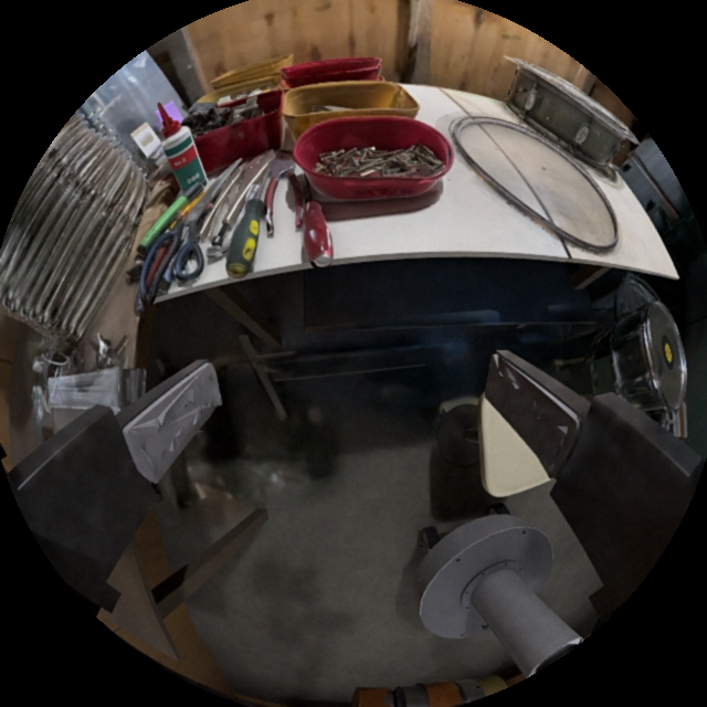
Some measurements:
**Question:** Need to know if the shiny silver cylinder at (x=639, y=350) is further from the camera than the red-handled pliers at (x=280, y=169).
1: No
2: Yes
**Answer:** 2

**Question:** Of point (x=405, y=214) and point (x=520, y=486), which sits deeper in the scene?
1: point (x=520, y=486)
2: point (x=405, y=214)
**Answer:** 1

**Question:** camera-to-point (x=294, y=593) minus camera-to-red bin at (x=308, y=151)?
1: 38 centimeters
2: 55 centimeters
**Answer:** 2

**Question:** Which lies at the greater depth: point (x=166, y=567) or the red-handled screwdriver at (x=315, y=241)?
1: the red-handled screwdriver at (x=315, y=241)
2: point (x=166, y=567)
**Answer:** 2

**Question:** Is it point (x=320, y=232) or point (x=523, y=550) that's farther from the camera?
1: point (x=320, y=232)
2: point (x=523, y=550)
**Answer:** 2

**Question:** How much distance separates the camera from point (x=210, y=133)?
1: 11 centimeters
2: 51 centimeters
3: 24 centimeters
**Answer:** 3

